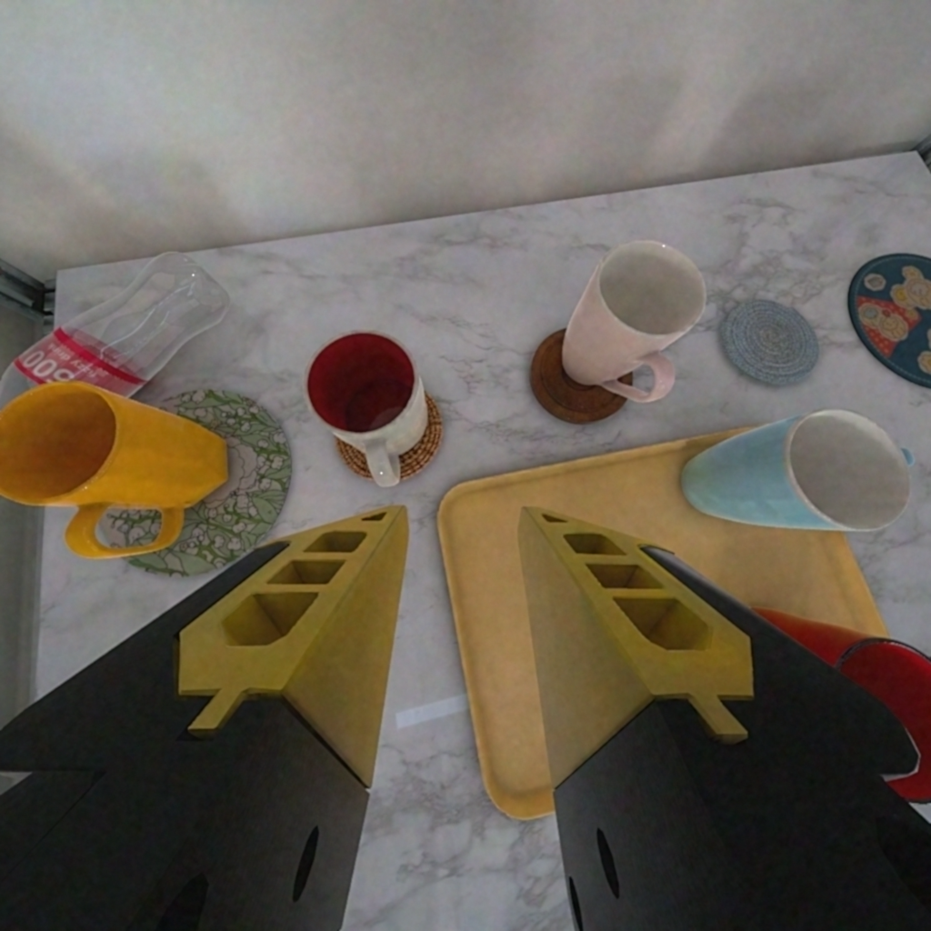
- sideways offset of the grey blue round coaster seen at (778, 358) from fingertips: 0.35 m to the right
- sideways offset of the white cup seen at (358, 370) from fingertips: 0.09 m to the left
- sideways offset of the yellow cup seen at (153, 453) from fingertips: 0.22 m to the left
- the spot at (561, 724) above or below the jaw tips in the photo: below
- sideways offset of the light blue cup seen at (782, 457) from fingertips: 0.21 m to the right
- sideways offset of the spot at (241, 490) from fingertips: 0.21 m to the left
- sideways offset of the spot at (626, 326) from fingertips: 0.11 m to the right
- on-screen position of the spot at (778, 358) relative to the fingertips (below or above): above
